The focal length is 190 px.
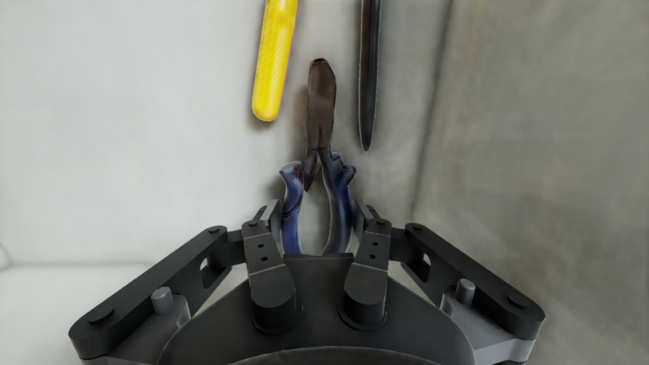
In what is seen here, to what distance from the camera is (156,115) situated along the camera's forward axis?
14.5cm

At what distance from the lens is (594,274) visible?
6.3cm

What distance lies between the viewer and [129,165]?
155mm

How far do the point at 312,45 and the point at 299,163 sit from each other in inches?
3.30

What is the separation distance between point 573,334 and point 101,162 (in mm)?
285

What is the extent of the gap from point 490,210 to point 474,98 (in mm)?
63

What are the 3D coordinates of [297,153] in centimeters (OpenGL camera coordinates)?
(-2.2, 2.3, -15.8)

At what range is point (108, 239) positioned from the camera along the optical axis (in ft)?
0.571

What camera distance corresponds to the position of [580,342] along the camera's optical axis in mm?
66

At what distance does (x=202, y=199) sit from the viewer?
0.166m

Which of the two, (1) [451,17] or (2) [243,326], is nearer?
(2) [243,326]

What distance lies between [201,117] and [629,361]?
0.226m

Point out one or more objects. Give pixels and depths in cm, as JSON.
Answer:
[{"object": "blue handled pliers", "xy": [334, 184], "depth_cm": 13.5}, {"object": "yellow screwdriver", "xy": [266, 111], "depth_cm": 13.1}]

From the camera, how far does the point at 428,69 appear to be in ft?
0.472

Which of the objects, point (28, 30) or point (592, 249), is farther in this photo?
point (28, 30)

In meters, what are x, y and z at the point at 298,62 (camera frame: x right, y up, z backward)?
(-0.019, 0.086, -0.139)

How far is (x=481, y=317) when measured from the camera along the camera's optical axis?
0.211ft

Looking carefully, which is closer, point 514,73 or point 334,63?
point 514,73
